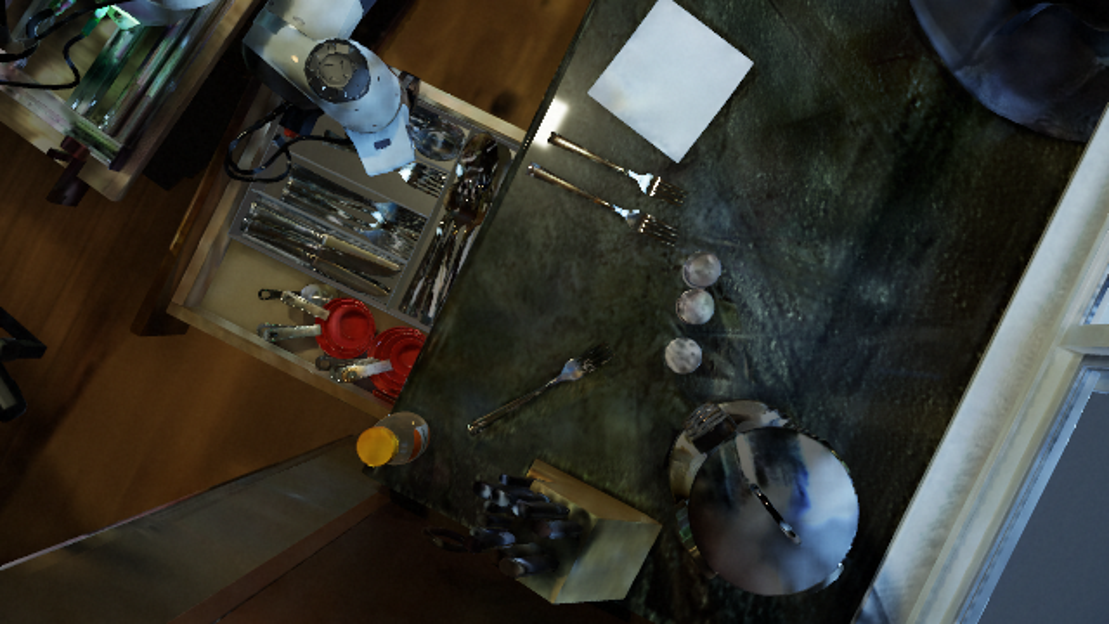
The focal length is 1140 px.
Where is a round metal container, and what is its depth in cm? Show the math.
Location: (803, 500)
Opposite edges: (721, 442), (824, 580)
Span in the image = √((824 − 721)² + (580 − 442)²) = 172 px
Real span ≈ 16.5 cm
Distance = focal length × real span ÷ span in the image = 1140 × 16.5 ÷ 172 = 109.4 cm
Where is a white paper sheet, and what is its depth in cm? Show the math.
Location: (680, 52)
Opposite edges: (632, 128), (708, 29)
Span in the image = √((708 − 632)² + (128 − 29)²) = 125 px
Real span ≈ 15.7 cm
Distance = focal length × real span ÷ span in the image = 1140 × 15.7 ÷ 125 = 143.2 cm
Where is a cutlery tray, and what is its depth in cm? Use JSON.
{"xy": [331, 163], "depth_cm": 162.4}
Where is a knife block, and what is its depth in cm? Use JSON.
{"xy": [584, 526], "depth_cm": 123.1}
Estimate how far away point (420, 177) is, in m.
1.610
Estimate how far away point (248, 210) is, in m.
1.608
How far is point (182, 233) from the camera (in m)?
1.528
